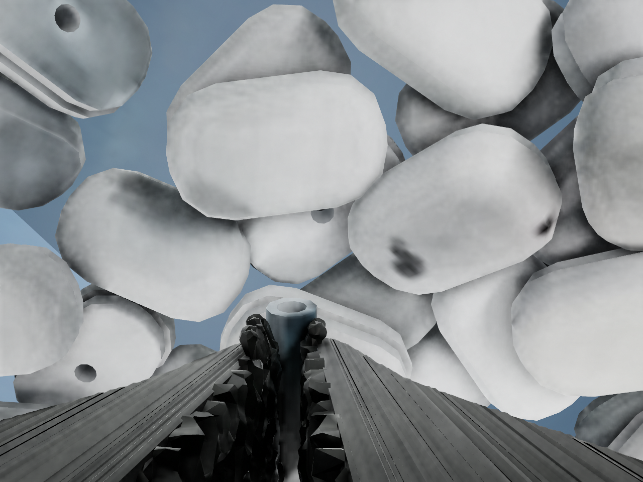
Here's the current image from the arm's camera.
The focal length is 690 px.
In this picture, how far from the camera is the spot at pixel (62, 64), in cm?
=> 10.0 cm.
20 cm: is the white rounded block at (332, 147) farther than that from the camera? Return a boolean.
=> false
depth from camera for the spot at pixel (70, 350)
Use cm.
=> Its depth is about 12.3 cm.
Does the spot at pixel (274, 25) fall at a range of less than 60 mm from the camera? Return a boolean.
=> false
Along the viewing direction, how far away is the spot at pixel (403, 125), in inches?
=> I'd estimate 4.4 in.
